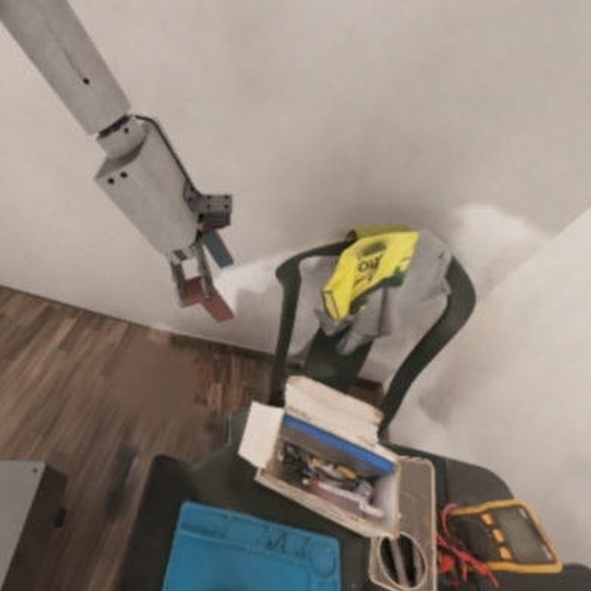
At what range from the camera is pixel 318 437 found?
484 millimetres

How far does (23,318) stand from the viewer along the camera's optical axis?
116.7 centimetres

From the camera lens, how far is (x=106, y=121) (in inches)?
7.00

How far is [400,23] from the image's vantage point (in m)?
0.585

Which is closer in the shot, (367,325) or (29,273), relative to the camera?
(367,325)

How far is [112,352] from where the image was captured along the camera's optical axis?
1225 millimetres

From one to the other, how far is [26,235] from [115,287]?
39.6cm

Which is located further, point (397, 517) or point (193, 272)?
point (193, 272)

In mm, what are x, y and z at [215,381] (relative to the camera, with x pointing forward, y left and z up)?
(1314, 410, -392)

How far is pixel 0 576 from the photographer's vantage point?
0.487 metres

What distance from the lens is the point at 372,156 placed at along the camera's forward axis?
2.479 feet

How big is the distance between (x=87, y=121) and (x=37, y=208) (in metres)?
1.082

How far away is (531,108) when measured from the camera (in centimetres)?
69.3

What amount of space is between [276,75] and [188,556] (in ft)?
2.829

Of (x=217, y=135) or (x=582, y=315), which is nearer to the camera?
(x=217, y=135)

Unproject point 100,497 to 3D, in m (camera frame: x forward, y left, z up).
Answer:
(0.907, 0.703, -0.708)

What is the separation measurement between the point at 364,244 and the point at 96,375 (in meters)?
1.217

